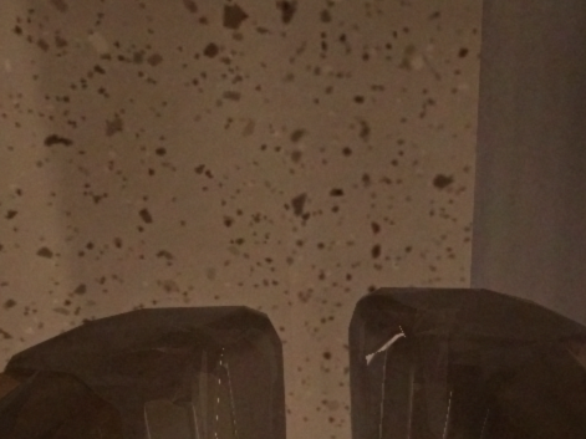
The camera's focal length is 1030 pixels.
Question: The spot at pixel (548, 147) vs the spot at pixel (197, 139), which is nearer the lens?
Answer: the spot at pixel (548, 147)

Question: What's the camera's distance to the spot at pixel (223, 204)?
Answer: 87.2 centimeters

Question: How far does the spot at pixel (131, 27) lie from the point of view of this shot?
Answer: 80.6 centimeters

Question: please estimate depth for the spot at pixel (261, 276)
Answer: 90.2 centimeters

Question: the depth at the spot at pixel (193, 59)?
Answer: 81.6 centimeters

